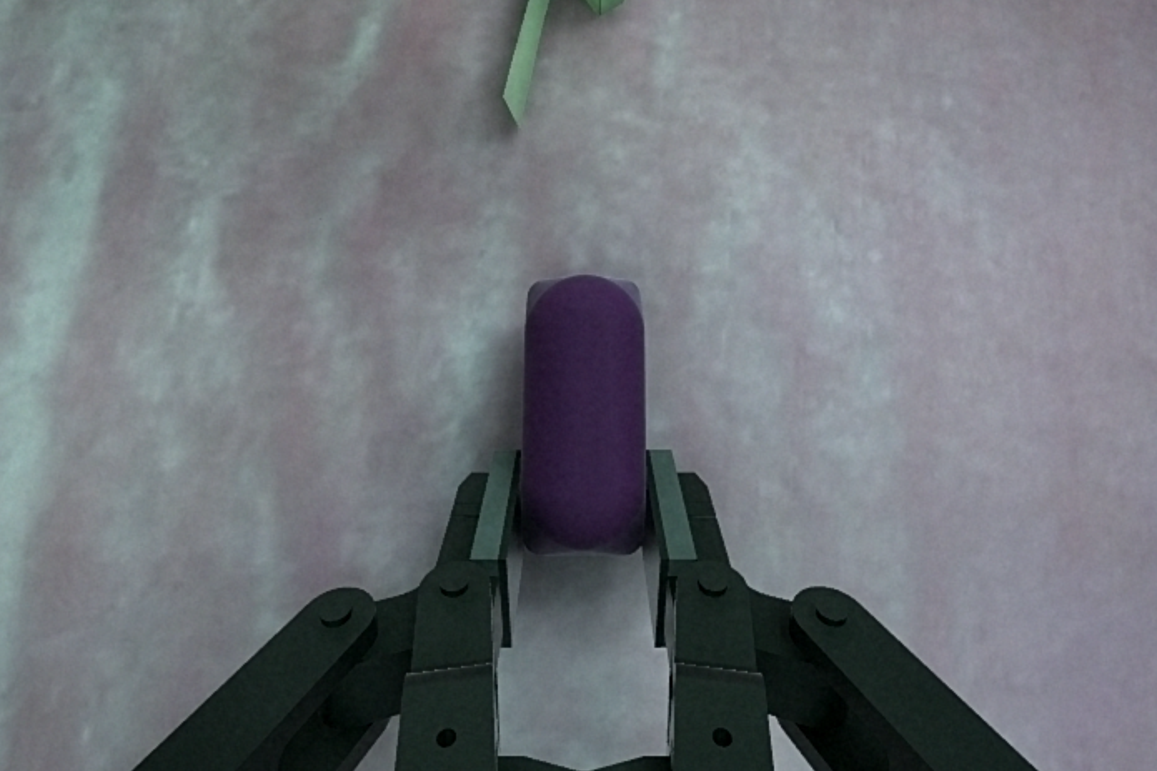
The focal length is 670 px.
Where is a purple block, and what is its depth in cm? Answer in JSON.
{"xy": [588, 408], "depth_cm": 13.0}
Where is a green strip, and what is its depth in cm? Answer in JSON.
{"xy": [521, 70], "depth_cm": 19.3}
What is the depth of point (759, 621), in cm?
11.2
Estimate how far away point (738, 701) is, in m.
0.088
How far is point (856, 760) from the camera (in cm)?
10.6
